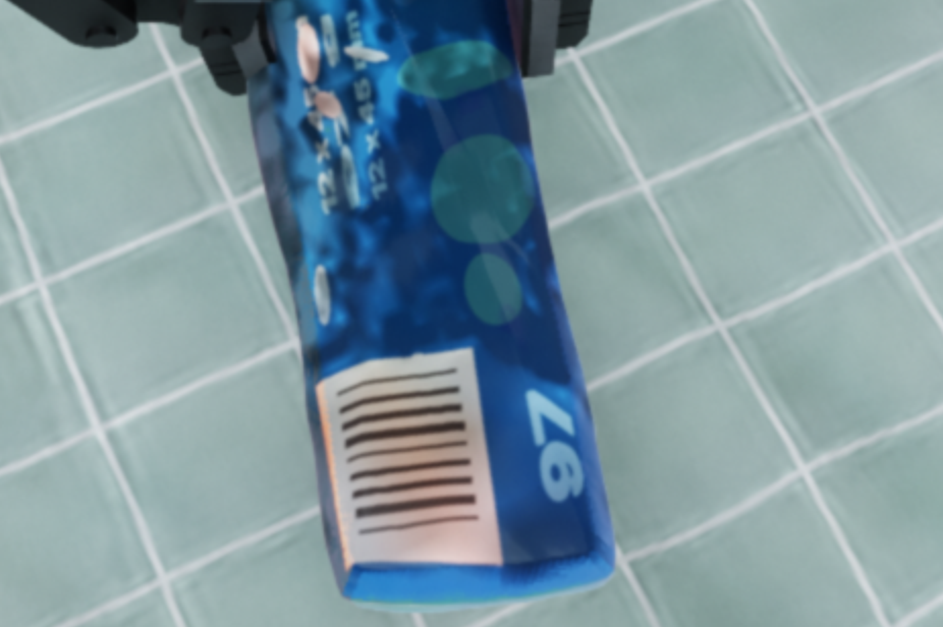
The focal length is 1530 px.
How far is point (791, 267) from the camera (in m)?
0.37
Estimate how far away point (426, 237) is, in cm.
26.9
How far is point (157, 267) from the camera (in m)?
0.37
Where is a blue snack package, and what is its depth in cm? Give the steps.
Pixel: (438, 184)
Edge pixels: (291, 288), (549, 242)
Size in the image = sqrt((549 - 291)^2 + (288 - 242)^2) = 262 px
Physical size: about 4.6 cm
Distance = focal length * physical size / size in the image = 1530 * 4.6 / 262 = 26.9 cm
